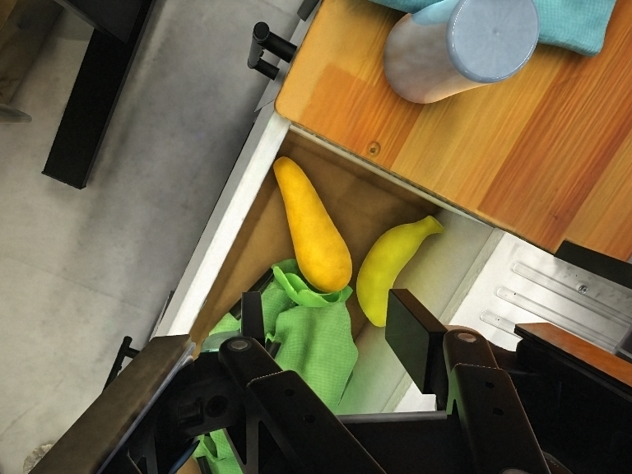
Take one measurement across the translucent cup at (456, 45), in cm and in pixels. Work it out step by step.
Real size ≈ 7.5 cm
Endpoints: (383, 68), (539, 19)
Size in pixels = √((539 − 383)² + (68 − 19)²) = 164 px
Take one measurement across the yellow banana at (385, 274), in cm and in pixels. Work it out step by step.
Real size ≈ 8.4 cm
Endpoints: (363, 310), (419, 220)
Size in pixels = √((419 − 363)² + (310 − 220)²) = 106 px
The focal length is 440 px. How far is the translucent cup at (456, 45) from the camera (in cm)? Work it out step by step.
Distance from the camera = focal length × real size / size in pixels = 440 × 7.5 / 164 = 20.1 cm
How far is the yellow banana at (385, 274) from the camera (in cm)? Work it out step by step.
Distance from the camera = focal length × real size / size in pixels = 440 × 8.4 / 106 = 34.9 cm
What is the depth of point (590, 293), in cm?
28.5
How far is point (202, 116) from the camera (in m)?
0.787
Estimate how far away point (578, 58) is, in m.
0.247
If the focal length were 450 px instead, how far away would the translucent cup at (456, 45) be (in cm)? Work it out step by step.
Distance from the camera = focal length × real size / size in pixels = 450 × 7.5 / 164 = 20.6 cm
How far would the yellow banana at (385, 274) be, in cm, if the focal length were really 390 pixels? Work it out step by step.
Distance from the camera = focal length × real size / size in pixels = 390 × 8.4 / 106 = 30.9 cm
